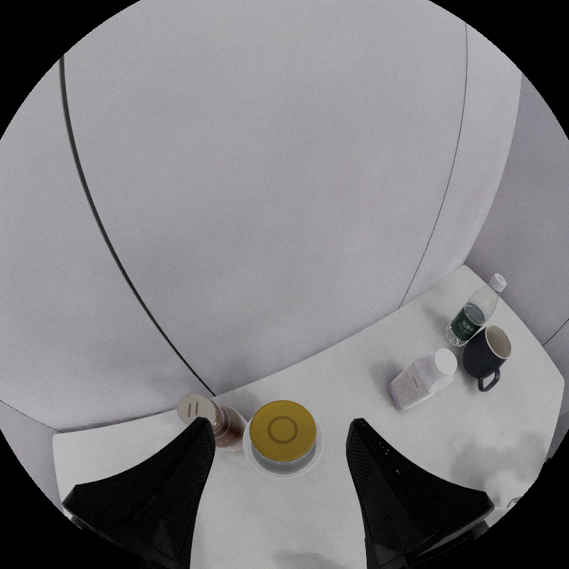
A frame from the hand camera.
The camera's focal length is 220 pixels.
Can you tell me which is farther away, the clear water bottle at (466, 330) or the spot at (509, 311)? The spot at (509, 311)
Give the depth of the white yogurt bottle at (418, 379) relative to the camera. 23.8 cm
How far do you reckon the clear water bottle at (466, 330) is from the white yogurt bottle at (418, 379)? 19.6 cm
depth from camera for the spot at (444, 204) 26.9 cm
Which lies at the greater depth: the spot at (490, 421) or the spot at (330, 190)? The spot at (490, 421)
The dark blue grey mug at (483, 355) — depth? 26.5 cm
What's the depth to the spot at (343, 120)? 12.9 cm
